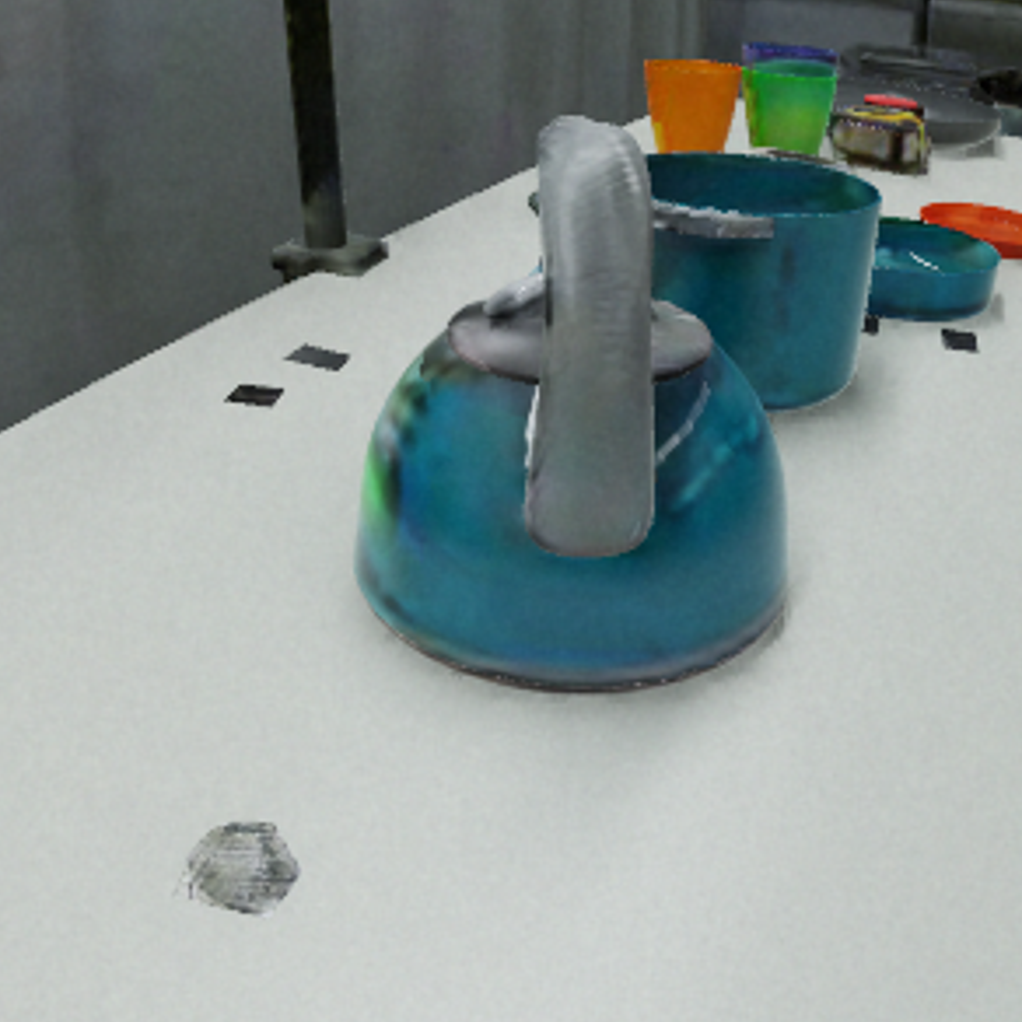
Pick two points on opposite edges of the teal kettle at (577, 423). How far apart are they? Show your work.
True size ≈ 10.7 cm
Edge pixels: (431, 339), (787, 543)
Size in pixels = √((787 − 431)² + (543 − 339)²) = 410 px
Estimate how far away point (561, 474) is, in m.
0.229
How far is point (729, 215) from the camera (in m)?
0.359
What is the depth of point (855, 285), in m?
0.387
